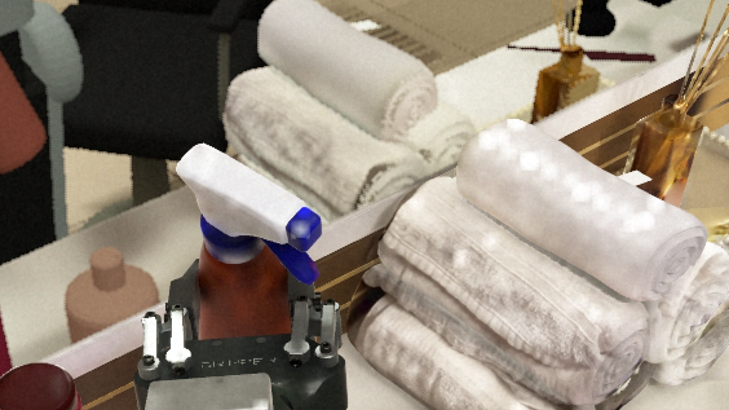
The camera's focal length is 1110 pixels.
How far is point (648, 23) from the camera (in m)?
1.11
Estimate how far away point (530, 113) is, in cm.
106.8
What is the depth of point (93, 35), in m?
0.72
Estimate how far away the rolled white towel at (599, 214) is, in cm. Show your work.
Real size ≈ 20.5 cm
Edges: (469, 138), (688, 267)
Apparent size = √((688 - 469)² + (267 - 138)²) = 254 px
Distance = focal length · real size / apparent size = 1110 · 20.5 / 254 = 89.6 cm
